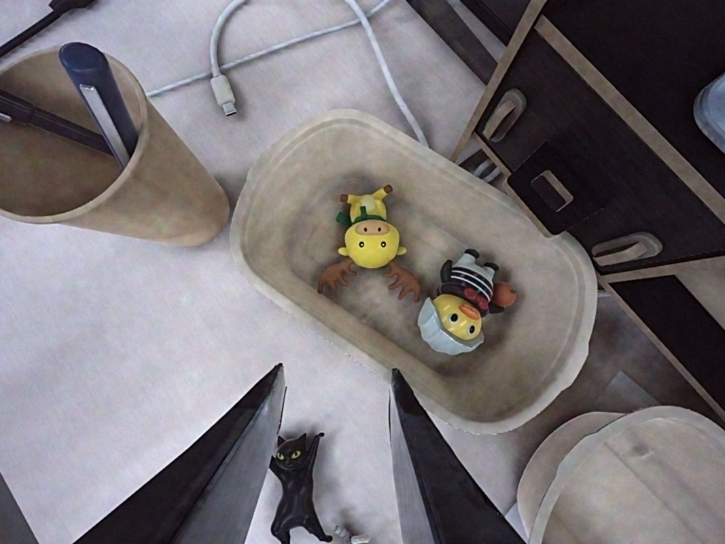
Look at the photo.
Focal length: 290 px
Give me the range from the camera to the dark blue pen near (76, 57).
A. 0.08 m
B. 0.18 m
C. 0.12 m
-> A
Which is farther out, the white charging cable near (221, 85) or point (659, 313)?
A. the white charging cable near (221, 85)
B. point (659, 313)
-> A
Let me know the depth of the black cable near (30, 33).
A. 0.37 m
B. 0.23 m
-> B
